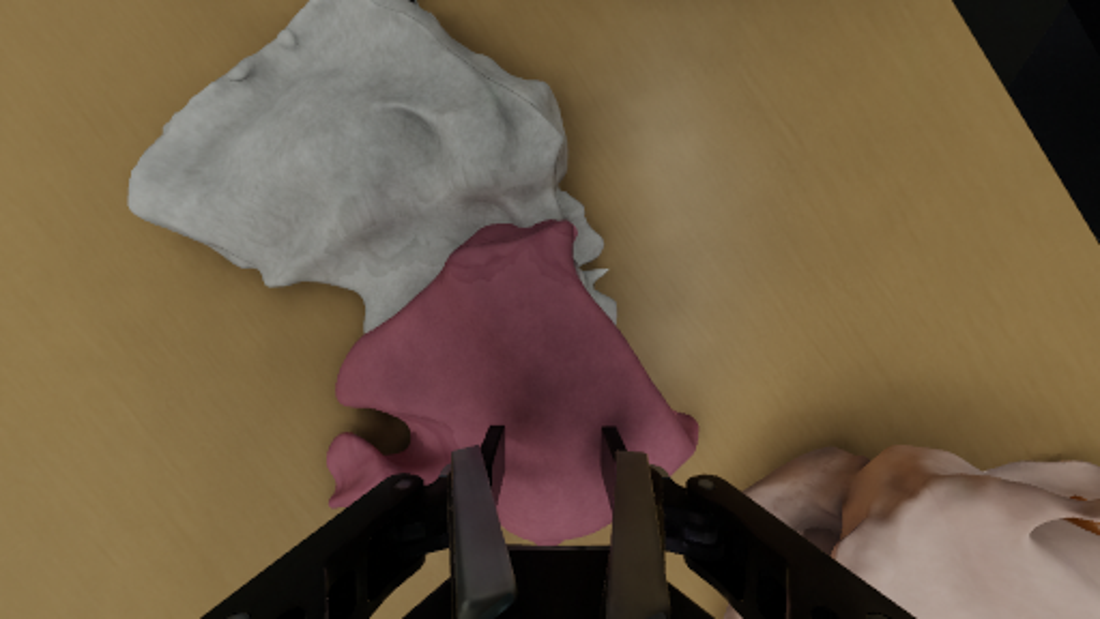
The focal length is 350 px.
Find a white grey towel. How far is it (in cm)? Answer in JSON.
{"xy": [252, 160], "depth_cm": 17.5}
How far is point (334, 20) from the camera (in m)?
0.186
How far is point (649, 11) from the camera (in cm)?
20.9
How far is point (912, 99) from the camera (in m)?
0.214
